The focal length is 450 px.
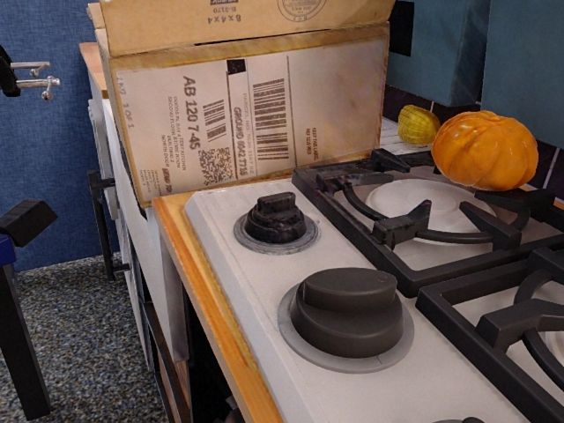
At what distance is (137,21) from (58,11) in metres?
0.751

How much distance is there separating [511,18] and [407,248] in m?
0.183

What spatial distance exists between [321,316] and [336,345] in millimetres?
13

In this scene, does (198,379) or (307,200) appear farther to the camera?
(198,379)

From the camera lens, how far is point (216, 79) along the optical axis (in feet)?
1.015

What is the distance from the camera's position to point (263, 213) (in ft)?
0.822

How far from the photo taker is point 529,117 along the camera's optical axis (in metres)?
0.315

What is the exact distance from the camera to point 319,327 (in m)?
0.178

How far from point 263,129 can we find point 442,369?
0.726 feet

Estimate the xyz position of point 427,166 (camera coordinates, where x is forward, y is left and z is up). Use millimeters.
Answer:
(359, -117, 36)

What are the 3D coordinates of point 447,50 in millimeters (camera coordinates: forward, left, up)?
(366, -135, 132)

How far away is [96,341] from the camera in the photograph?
0.927 m

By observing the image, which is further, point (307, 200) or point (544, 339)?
point (307, 200)

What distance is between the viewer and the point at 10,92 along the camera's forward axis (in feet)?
1.322

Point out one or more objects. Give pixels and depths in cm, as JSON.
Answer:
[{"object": "stove knob", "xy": [334, 310], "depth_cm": 18.5}, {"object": "orange toy pumpkin", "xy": [472, 159], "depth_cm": 26.9}, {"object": "yellow toy vegetable", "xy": [416, 128], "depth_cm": 41.4}]

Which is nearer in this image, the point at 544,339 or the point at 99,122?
the point at 544,339

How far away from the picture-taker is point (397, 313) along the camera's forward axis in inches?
7.33

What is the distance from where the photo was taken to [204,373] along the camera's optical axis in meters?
0.412
